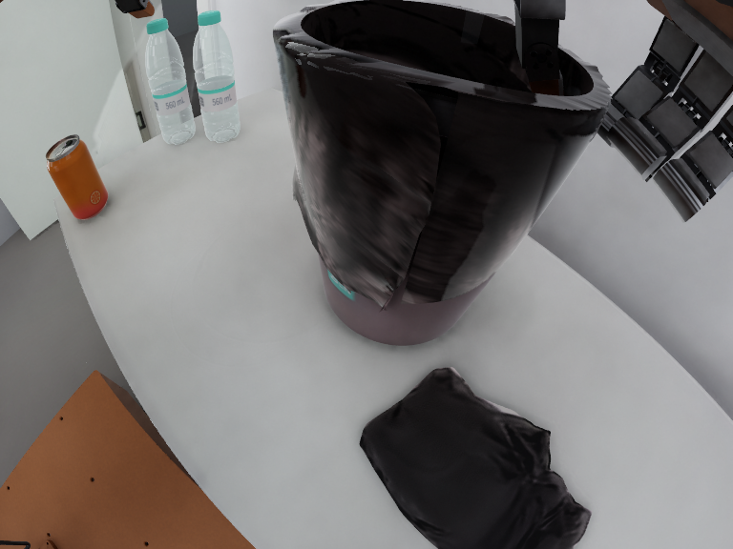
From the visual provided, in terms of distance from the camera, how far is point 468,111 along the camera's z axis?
0.110 metres

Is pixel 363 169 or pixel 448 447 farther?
pixel 448 447

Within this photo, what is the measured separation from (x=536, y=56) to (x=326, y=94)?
124mm

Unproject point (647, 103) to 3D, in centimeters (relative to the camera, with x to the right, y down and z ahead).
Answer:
(20.3, -12.4, 16.6)

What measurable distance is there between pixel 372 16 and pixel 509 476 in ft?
1.305

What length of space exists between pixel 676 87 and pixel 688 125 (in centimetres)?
5.7

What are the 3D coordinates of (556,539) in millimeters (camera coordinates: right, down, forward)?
(174, 243, 212)

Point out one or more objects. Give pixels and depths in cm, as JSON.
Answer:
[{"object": "folded black bag", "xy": [499, 475], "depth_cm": 24.9}, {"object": "clear bottle", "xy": [210, 63], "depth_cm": 38.5}, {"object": "orange can", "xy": [85, 182], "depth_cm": 33.9}]

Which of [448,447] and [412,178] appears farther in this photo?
[448,447]

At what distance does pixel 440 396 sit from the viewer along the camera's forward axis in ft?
0.958

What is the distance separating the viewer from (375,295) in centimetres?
24.4

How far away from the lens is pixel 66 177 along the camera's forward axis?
310mm

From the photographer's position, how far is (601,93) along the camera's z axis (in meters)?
0.130

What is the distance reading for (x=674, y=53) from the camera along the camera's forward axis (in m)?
0.129

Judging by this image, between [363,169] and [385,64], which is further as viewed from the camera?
[363,169]

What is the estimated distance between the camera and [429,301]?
243 mm

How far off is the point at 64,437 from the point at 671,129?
107.3 centimetres

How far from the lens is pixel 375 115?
0.122m
